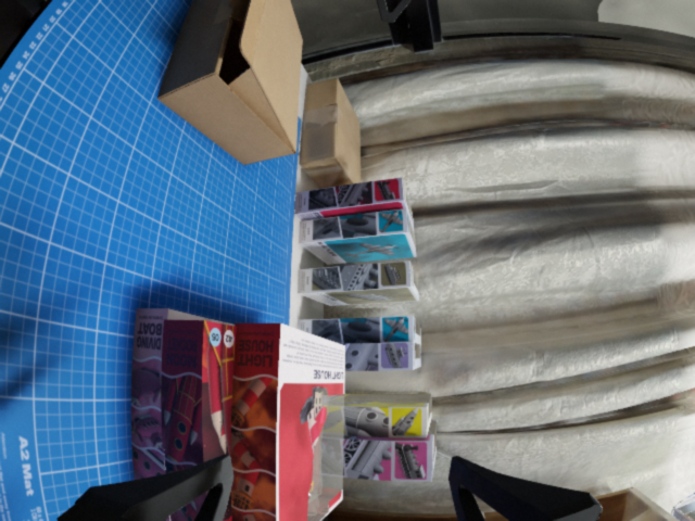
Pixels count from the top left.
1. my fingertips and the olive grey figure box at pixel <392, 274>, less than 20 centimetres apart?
No
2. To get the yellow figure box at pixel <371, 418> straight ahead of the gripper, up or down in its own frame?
down
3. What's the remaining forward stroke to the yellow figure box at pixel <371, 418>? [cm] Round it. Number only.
31
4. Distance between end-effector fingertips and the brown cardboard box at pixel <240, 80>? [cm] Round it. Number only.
29
